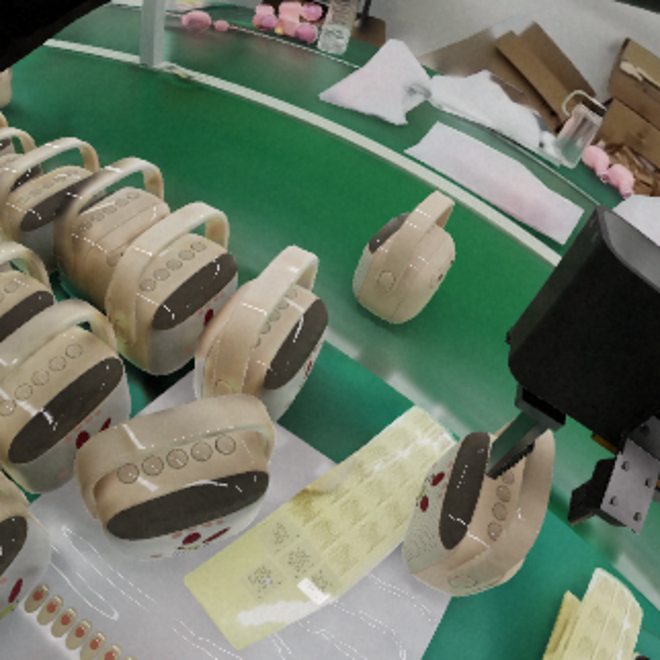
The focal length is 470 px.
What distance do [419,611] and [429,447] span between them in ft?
0.45

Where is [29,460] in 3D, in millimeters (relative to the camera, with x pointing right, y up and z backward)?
(-172, -68, -224)

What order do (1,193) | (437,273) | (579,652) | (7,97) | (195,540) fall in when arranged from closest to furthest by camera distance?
(195,540) < (579,652) < (1,193) < (437,273) < (7,97)

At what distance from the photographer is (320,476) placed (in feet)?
1.11

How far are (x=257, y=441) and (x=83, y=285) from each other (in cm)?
21.1

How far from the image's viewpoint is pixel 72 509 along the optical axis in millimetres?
273

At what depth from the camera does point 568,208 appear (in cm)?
71.7

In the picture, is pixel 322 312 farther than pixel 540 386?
Yes

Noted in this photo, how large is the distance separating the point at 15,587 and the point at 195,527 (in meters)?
0.11

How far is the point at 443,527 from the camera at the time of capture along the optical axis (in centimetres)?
26.3

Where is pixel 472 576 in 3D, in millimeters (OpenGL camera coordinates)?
(92, -142, -249)

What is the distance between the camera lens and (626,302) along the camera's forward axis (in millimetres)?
145

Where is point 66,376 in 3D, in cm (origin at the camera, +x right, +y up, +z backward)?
(-15.8, -2.2, -25.2)

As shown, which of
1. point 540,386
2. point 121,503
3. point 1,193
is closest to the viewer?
point 540,386

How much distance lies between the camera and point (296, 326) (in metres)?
0.32

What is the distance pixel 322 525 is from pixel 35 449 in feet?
0.66

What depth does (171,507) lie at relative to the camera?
0.22m

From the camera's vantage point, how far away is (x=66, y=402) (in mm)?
244

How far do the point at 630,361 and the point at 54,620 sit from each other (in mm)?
344

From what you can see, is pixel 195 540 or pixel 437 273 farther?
pixel 437 273

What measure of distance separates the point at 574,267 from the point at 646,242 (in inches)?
1.53

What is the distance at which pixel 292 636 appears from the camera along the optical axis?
0.26 metres
